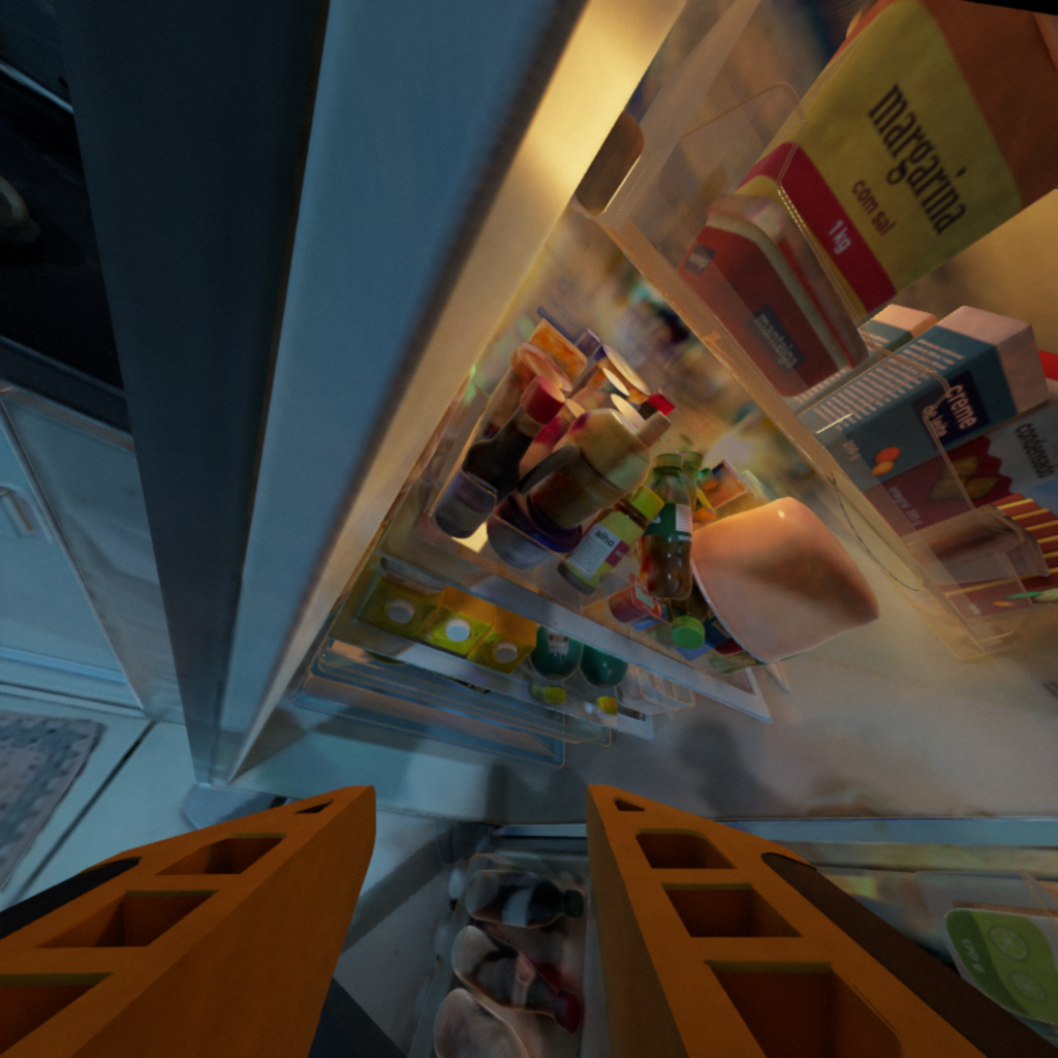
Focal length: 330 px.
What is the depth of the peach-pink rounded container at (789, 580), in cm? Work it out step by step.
Physical span ≈ 14.0 cm
Opposite edges: (755, 508), (813, 647)
Span in the image = sqrt((813 - 755)^2 + (647 - 508)^2) = 151 px
Depth = focal length * physical span / span in the image = 330 * 14.0 / 151 = 30.6 cm
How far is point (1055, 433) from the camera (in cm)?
20.5
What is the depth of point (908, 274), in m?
0.160
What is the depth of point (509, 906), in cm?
59.5
